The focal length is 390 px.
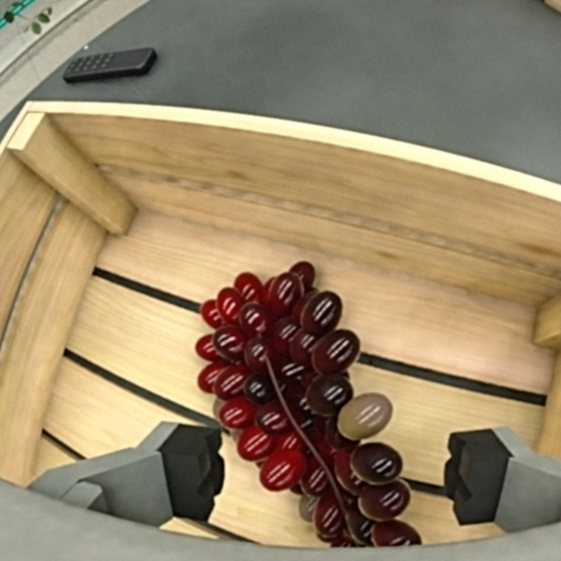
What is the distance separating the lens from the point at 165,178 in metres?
0.238

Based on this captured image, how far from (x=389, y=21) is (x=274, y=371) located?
1.197 feet

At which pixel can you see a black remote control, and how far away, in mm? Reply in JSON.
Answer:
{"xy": [92, 69], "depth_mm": 386}

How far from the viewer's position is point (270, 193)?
0.204 meters

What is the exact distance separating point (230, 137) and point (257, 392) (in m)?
0.133

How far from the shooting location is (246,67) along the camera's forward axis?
0.351 meters

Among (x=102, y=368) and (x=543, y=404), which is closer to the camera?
(x=543, y=404)

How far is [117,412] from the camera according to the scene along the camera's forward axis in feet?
0.864

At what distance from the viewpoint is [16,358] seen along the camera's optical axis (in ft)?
0.783

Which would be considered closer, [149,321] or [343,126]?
[149,321]

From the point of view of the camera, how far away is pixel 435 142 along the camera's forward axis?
0.286 m

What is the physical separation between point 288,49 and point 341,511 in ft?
1.296

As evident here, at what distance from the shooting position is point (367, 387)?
0.773ft

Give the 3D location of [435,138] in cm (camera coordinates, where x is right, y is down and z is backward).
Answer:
(12.5, -11.6, -28.7)

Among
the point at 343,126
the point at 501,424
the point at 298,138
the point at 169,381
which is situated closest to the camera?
the point at 298,138

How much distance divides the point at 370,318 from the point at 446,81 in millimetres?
232

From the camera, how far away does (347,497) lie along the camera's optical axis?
184mm

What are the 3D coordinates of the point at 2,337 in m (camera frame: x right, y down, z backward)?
(-0.274, 0.056, -0.317)
